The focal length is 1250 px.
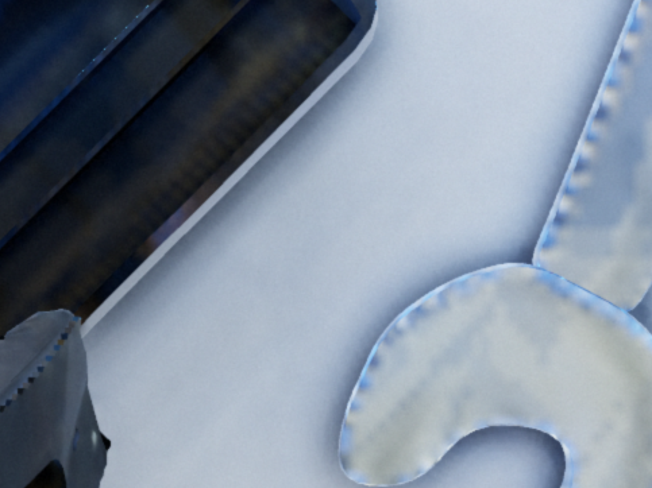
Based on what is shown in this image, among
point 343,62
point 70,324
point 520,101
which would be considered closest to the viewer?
point 70,324

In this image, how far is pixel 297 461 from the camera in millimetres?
206

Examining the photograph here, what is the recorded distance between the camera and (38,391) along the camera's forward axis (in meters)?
0.10

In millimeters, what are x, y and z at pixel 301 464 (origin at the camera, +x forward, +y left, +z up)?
(206, 4, -36)

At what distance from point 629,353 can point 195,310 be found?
2.78 inches

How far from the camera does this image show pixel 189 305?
0.21 m

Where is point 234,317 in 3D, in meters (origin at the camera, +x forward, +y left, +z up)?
(0.206, 0.015, -0.012)

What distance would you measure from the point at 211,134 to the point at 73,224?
27mm

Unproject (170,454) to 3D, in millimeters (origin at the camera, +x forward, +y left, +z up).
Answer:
(207, 25, -35)

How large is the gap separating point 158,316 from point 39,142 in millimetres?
34

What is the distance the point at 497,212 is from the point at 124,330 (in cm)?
6.4

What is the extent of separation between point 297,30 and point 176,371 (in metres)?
0.06

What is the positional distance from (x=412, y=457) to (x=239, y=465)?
0.03 metres

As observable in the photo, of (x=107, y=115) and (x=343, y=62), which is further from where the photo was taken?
(x=107, y=115)

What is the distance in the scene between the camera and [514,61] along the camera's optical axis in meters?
0.20

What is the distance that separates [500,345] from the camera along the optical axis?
0.20 m

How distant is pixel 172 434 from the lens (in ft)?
0.68

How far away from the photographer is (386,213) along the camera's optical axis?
0.20 meters

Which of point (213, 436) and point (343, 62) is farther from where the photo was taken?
point (213, 436)

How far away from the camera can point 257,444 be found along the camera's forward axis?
0.677 ft

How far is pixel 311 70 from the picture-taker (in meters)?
0.20

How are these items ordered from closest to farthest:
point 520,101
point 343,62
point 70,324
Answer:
point 70,324 → point 343,62 → point 520,101

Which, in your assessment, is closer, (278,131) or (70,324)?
(70,324)
